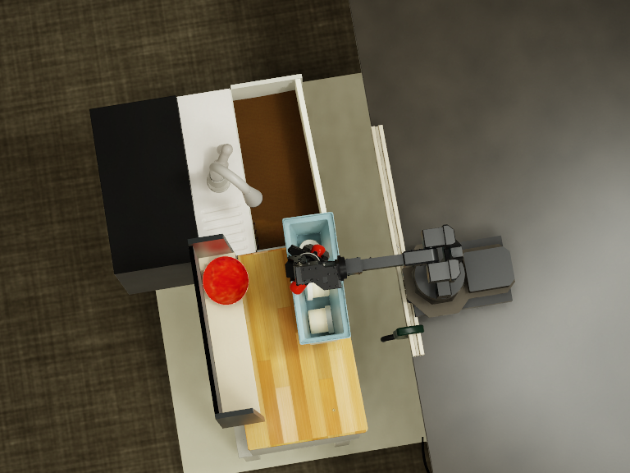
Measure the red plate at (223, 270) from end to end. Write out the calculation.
Physical size ~ 9.9 cm
Edges: (225, 256), (225, 305)
Size in pixels = 305 - 256 = 49 px
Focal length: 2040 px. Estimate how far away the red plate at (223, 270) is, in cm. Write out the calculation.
Depth = focal length * physical size / size in pixels = 2040 * 9.9 / 49 = 412.2 cm
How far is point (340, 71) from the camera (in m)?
5.048
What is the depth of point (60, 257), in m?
4.977
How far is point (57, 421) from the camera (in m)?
4.919
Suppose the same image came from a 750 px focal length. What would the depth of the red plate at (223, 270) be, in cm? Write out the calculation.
Depth = focal length * physical size / size in pixels = 750 * 9.9 / 49 = 151.5 cm
